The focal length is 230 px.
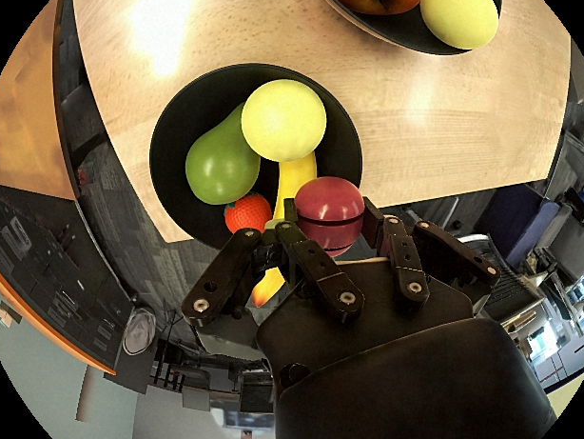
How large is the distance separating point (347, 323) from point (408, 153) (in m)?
0.22

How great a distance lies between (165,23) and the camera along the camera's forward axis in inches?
5.00

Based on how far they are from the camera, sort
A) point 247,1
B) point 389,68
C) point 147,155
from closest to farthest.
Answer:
1. point 247,1
2. point 389,68
3. point 147,155

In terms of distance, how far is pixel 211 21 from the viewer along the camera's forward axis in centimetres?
13.5

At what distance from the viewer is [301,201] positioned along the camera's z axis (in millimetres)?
138

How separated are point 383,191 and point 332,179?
14.3cm

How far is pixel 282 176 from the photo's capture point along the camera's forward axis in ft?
0.62

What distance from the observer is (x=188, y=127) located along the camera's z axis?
0.17m

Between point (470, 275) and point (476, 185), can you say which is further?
point (476, 185)

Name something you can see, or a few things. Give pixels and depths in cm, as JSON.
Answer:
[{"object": "yellow fruit", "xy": [452, 23], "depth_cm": 7.7}]

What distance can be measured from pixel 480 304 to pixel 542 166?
430 millimetres

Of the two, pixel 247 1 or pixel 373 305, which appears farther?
pixel 247 1

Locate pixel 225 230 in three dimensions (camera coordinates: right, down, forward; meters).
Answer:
(-0.068, 0.012, 0.227)

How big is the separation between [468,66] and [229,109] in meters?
0.26

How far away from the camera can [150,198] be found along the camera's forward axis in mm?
245

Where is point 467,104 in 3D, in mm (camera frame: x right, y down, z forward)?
(201, -133, 182)

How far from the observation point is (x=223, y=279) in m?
0.08

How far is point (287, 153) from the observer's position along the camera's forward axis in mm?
140
